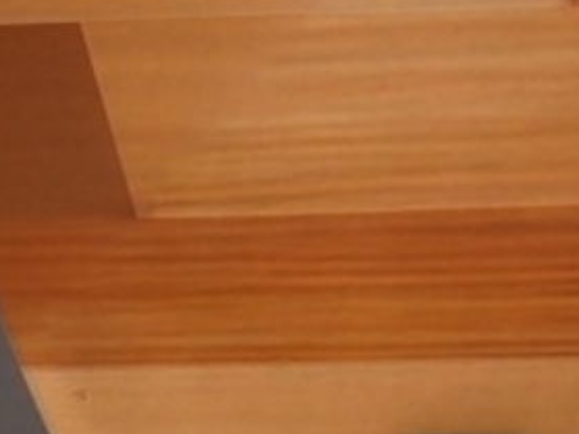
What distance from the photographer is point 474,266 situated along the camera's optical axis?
73 millimetres

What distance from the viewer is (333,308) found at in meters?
0.084

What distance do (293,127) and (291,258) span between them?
0.023 meters

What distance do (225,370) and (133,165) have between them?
0.139ft

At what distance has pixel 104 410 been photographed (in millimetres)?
106

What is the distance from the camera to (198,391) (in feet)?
0.321

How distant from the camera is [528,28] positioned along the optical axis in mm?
63

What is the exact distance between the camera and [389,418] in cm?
8.6

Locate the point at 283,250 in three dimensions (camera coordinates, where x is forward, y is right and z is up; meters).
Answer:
(0.084, 0.000, -0.007)

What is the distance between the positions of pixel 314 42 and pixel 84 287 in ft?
0.208

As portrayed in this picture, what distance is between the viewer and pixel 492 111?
0.067 m

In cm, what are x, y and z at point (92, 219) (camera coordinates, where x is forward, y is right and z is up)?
(9.3, -3.2, -0.2)

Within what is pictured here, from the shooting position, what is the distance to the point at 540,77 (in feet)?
0.208

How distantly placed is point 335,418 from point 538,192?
6.3 cm

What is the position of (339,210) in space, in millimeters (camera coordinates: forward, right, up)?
(79, 10, 1)

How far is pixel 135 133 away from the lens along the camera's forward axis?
0.087 metres
